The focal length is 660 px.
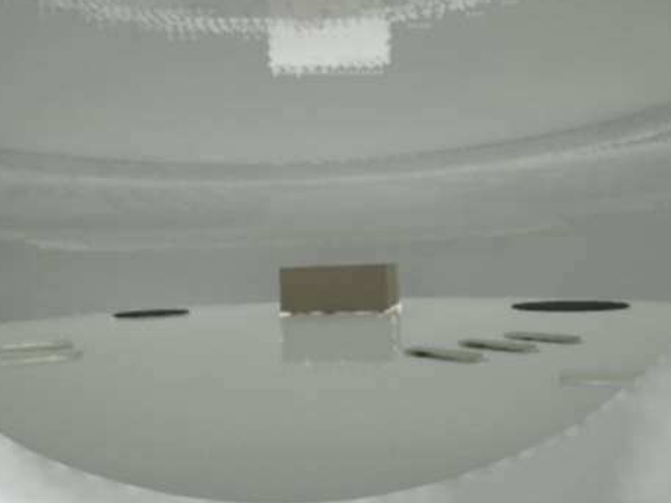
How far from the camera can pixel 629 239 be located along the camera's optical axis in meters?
0.11

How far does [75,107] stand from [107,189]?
0.142ft

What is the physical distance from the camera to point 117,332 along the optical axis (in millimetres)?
78

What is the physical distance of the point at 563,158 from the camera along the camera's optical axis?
0.360ft

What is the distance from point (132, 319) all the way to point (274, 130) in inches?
1.37

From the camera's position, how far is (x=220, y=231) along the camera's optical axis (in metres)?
0.13

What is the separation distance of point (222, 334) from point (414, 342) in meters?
0.02

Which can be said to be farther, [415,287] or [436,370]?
[415,287]

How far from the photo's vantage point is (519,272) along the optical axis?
0.12 metres

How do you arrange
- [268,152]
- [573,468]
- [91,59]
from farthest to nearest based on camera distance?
[268,152] > [91,59] > [573,468]

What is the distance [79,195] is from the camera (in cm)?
11.5

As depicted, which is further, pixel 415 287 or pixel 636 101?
pixel 415 287

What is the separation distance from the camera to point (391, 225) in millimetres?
132

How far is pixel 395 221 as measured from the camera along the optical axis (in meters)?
0.13

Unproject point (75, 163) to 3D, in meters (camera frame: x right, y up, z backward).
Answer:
(-0.044, 0.015, -0.110)

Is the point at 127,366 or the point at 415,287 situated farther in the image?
the point at 415,287

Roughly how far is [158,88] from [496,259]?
7.4 cm

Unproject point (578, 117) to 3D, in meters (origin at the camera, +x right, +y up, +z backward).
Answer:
(0.035, 0.019, -0.095)

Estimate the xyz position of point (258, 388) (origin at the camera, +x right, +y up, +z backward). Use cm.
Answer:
(-0.5, -0.8, -4.0)

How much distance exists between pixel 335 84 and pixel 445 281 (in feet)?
0.21

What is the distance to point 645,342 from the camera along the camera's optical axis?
0.05 metres

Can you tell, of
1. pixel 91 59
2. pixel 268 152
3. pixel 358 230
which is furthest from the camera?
pixel 358 230

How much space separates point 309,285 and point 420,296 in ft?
0.13
